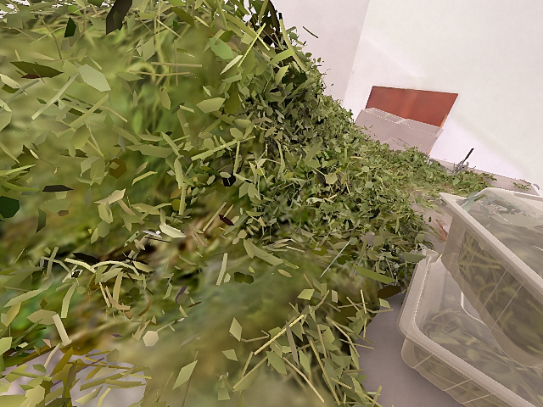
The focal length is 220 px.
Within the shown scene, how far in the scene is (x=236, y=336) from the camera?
5.47 inches

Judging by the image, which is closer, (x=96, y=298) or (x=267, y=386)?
(x=267, y=386)

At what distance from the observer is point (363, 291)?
196 millimetres

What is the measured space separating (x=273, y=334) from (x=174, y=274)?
3.70 inches

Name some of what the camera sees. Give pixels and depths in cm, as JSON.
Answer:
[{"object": "green herb mound", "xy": [183, 47], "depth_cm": 15.8}]

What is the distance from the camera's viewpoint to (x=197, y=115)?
0.162 m

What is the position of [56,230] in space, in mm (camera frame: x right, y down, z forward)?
(-158, 20, 158)

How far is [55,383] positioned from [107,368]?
2.5cm

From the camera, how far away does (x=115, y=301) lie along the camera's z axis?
0.453ft

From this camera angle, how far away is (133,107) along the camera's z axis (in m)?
0.164

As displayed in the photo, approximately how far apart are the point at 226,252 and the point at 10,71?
194 millimetres

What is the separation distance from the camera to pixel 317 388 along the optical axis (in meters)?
0.127

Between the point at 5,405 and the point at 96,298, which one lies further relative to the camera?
the point at 96,298

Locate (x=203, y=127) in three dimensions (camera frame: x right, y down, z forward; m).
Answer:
(-0.051, -0.056, 0.160)

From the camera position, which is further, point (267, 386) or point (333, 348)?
point (333, 348)

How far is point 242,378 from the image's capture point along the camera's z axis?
123mm

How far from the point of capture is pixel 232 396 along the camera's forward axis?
0.118 m

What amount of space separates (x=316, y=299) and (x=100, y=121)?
8.54 inches
